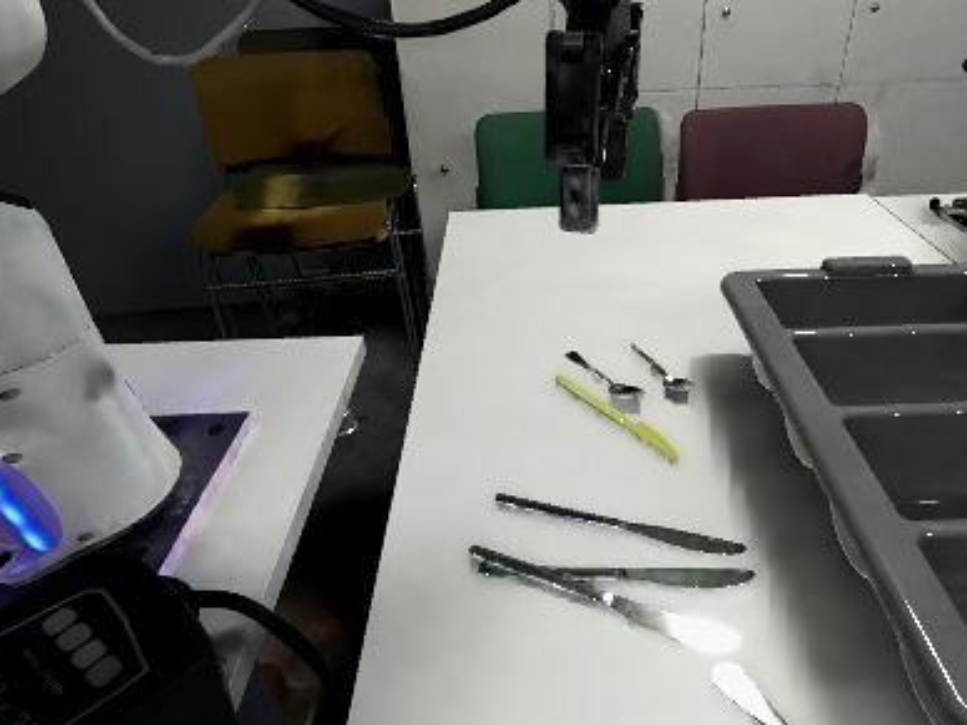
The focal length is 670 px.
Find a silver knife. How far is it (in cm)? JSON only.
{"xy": [686, 539], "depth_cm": 55.1}
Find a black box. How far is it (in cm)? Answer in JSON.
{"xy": [128, 701], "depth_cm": 35.0}
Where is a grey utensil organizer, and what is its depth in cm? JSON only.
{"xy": [895, 394], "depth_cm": 65.4}
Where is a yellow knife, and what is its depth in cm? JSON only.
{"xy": [654, 442], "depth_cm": 65.1}
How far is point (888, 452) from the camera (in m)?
0.539
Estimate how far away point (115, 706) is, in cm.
34.8
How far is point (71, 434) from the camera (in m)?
0.466
